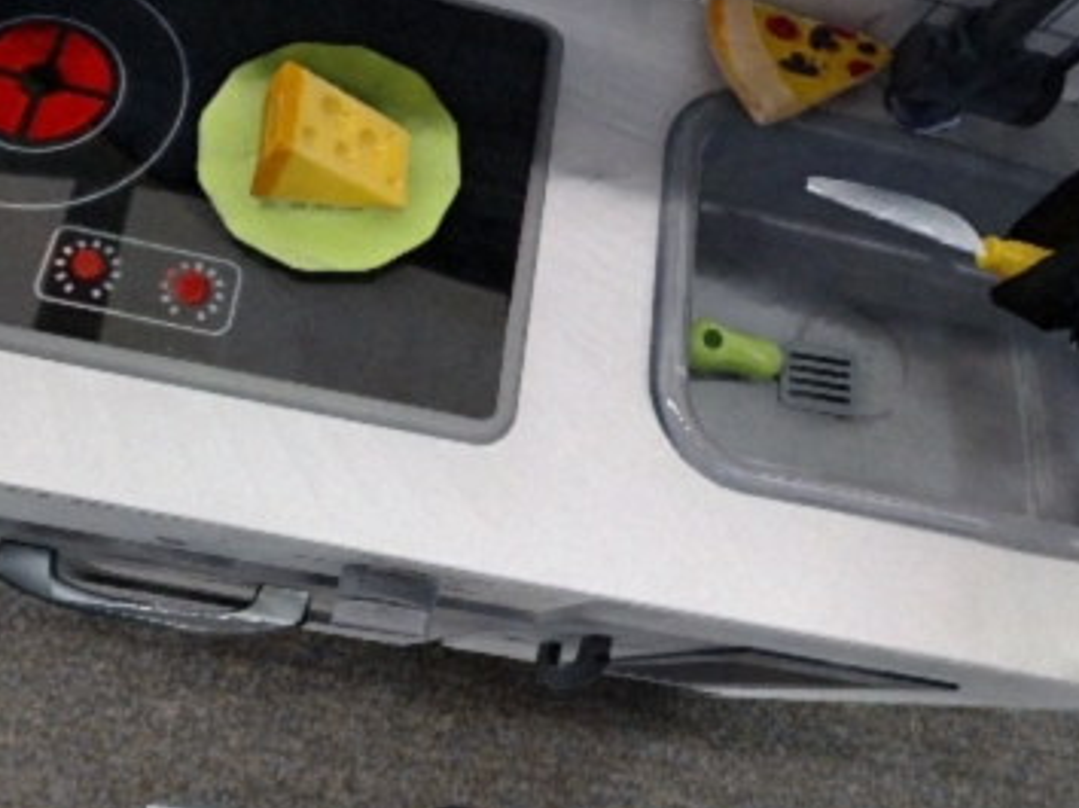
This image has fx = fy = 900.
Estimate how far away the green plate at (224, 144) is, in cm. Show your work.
Actual size ≈ 9.7 cm
Edges: (198, 157), (457, 157)
Size in pixels = 457 − 198 = 259 px
Distance = focal length × actual size / size in pixels = 900 × 9.7 / 259 = 33.7 cm
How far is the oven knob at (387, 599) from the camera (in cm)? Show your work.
Actual size ≈ 3.7 cm
Edges: (335, 592), (435, 606)
Size in pixels = √((435 − 335)² + (606 − 592)²) = 101 px
Distance = focal length × actual size / size in pixels = 900 × 3.7 / 101 = 33.0 cm
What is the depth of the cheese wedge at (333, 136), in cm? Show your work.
Actual size ≈ 4.1 cm
Edges: (326, 203), (338, 92)
Size in pixels = √((338 − 326)² + (203 − 92)²) = 112 px
Distance = focal length × actual size / size in pixels = 900 × 4.1 / 112 = 32.9 cm
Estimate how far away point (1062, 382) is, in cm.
43.4
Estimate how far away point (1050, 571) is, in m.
0.344
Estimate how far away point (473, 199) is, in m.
0.353
